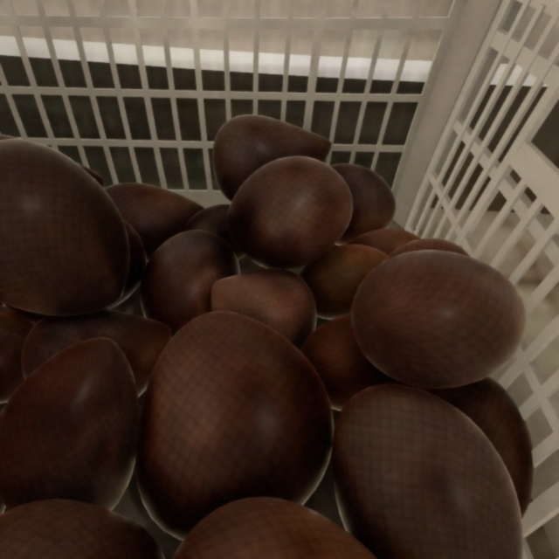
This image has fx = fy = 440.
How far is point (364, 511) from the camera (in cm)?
10.7
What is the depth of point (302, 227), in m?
0.18
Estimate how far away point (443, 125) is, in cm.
23.9
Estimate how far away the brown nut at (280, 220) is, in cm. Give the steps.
Physical size: about 5.5 cm
Edge pixels: (246, 255), (333, 168)
Size in pixels = sqrt((333 - 246)^2 + (255 - 168)^2) = 123 px
Distance from the camera = focal length * physical size / size in pixels = 440 * 5.5 / 123 = 19.7 cm
